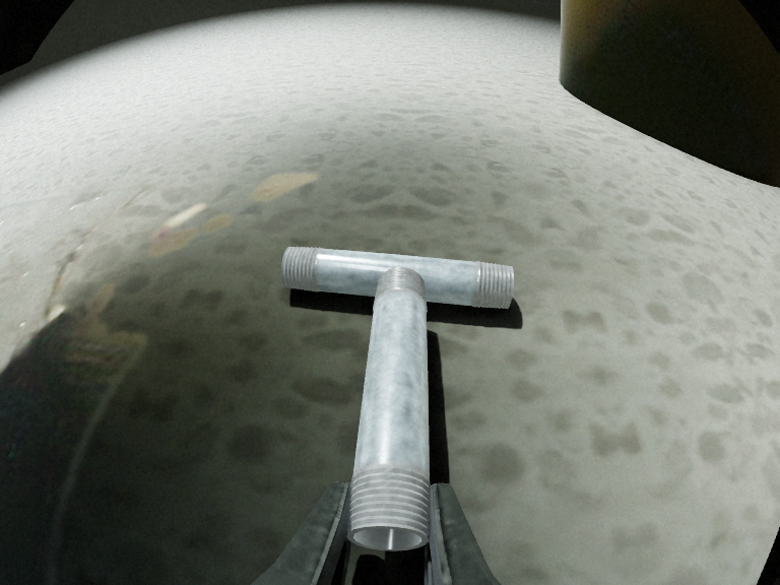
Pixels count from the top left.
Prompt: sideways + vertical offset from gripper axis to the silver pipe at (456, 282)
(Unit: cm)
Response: 2.3 centimeters right and 2.1 centimeters up

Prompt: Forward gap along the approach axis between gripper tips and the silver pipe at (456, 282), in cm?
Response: Approx. 8.8 centimeters

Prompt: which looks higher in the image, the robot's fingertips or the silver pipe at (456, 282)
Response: The silver pipe at (456, 282)

